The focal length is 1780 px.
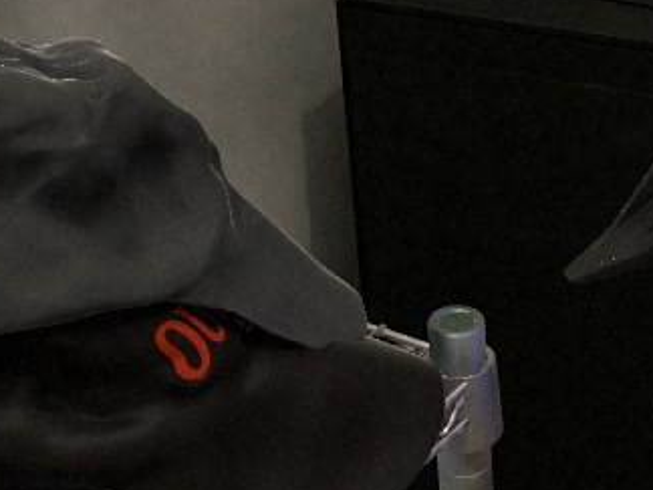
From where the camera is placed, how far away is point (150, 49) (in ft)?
5.939

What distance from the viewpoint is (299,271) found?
758mm

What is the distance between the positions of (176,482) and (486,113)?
4.014 feet

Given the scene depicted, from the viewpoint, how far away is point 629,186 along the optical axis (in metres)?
1.828

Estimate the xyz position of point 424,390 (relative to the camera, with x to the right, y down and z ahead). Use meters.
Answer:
(0.041, 0.062, 0.753)

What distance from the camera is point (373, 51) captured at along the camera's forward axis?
1910 mm

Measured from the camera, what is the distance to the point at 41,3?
1645 millimetres

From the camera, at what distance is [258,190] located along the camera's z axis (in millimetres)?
2049

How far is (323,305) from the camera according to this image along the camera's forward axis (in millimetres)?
758

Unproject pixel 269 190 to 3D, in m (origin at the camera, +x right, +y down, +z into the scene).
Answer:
(-0.066, -0.062, 2.069)

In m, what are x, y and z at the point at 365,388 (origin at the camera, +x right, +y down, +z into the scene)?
(0.016, 0.059, 0.733)

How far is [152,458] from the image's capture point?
684mm

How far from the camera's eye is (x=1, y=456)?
67.1 cm
